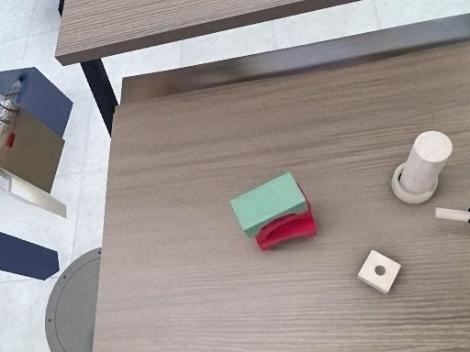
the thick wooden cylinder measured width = 0.028 m
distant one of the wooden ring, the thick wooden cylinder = The wooden ring
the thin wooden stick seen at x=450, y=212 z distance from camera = 0.346 m
